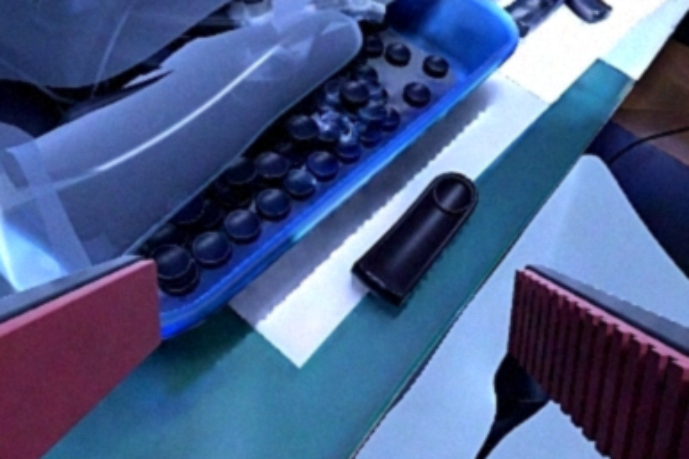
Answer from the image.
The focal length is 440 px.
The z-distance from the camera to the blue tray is 28.2 centimeters.
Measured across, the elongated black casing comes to 2.6 centimeters.
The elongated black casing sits 21.9 centimeters from the camera.
